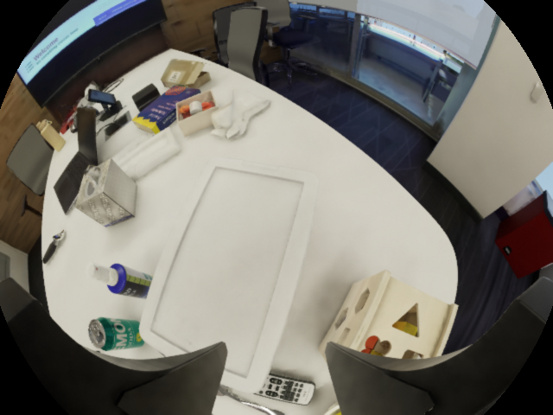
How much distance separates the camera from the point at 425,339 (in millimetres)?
174

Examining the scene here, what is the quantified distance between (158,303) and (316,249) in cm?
29.2

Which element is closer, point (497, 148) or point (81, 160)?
point (81, 160)

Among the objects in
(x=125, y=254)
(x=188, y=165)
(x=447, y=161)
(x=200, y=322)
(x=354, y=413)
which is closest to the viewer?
(x=354, y=413)

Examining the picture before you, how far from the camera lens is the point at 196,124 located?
542 millimetres

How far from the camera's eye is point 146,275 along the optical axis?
0.300 metres

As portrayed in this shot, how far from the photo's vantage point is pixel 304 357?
0.286 m

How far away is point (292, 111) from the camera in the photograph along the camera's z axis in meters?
0.579

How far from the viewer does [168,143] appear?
0.528 m

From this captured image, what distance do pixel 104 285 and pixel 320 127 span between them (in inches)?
28.60

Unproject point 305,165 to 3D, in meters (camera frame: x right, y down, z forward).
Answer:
(0.069, -0.100, 0.474)

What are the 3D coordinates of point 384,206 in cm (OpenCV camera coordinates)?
(24.2, -0.3, 41.0)

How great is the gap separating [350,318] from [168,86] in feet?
3.590

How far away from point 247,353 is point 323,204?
318mm

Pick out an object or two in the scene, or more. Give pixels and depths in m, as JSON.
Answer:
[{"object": "spray bottle cap", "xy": [97, 274], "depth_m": 0.189}, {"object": "grey tissue box", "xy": [111, 189], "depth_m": 0.361}, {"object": "white lid", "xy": [261, 217], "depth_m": 0.285}, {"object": "tan container", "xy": [57, 143], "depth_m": 0.677}, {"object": "small wooden box", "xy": [191, 128], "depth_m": 0.546}, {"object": "black laptop", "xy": [67, 193], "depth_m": 0.504}]

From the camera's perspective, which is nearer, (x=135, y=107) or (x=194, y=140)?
(x=194, y=140)

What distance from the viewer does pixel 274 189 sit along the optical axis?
0.304 meters

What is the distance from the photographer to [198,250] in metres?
0.270
